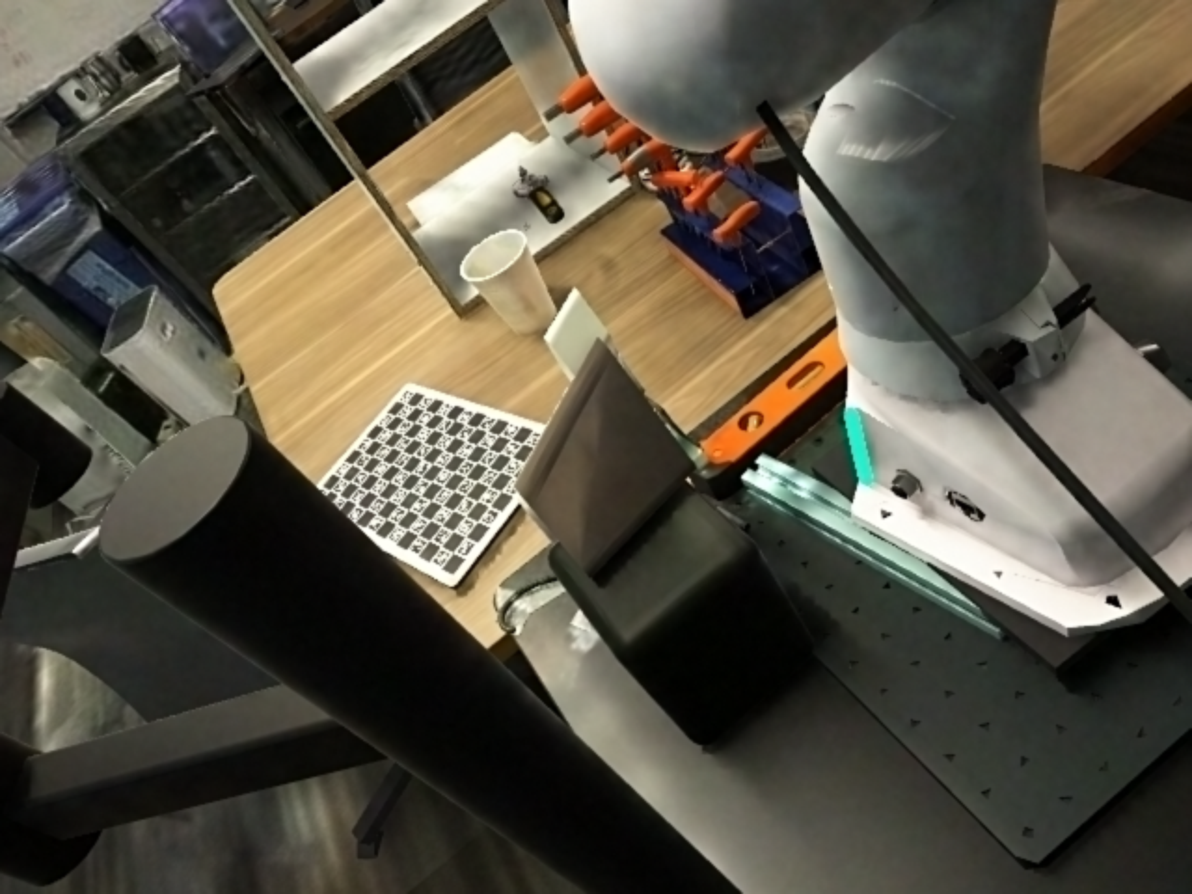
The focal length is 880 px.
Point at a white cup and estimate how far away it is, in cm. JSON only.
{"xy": [516, 270], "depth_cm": 102.9}
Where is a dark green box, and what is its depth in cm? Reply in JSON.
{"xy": [732, 630], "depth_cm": 49.6}
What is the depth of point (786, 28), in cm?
29.9
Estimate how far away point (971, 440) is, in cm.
45.4
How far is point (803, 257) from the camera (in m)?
0.967
